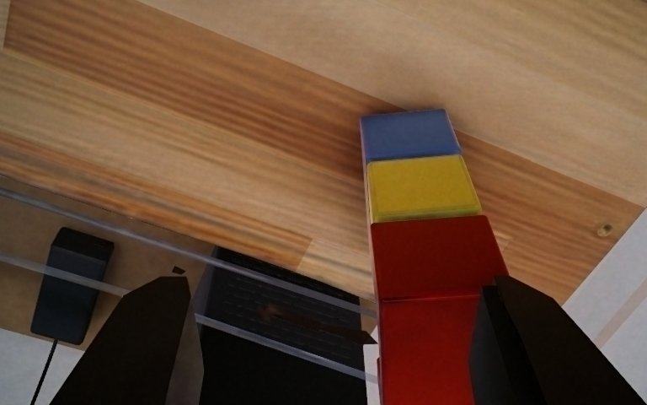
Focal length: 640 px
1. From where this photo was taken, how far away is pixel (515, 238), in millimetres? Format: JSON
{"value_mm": 240}
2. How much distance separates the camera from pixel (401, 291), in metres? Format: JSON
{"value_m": 0.14}
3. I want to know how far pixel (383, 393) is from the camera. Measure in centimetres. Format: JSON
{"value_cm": 16}
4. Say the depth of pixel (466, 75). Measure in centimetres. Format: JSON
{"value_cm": 20}
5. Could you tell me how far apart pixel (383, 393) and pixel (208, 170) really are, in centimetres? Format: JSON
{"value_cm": 10}
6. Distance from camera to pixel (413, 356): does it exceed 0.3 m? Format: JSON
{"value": false}
